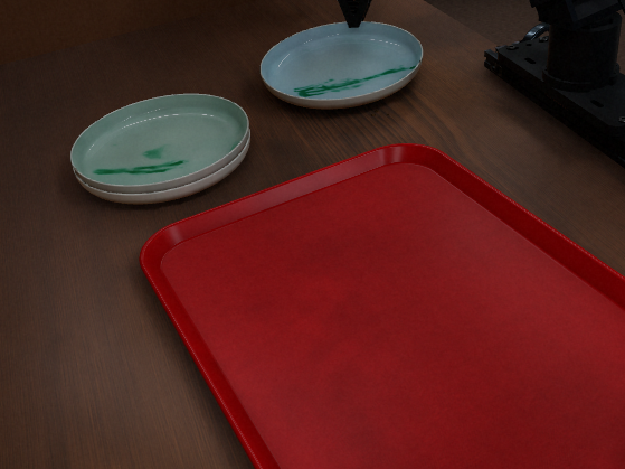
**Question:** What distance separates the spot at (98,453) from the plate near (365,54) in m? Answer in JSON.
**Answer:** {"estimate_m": 0.590}

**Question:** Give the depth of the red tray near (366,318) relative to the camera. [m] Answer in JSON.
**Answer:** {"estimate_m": 0.597}

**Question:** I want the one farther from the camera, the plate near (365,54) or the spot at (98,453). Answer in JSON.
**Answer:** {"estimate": "plate near (365,54)"}

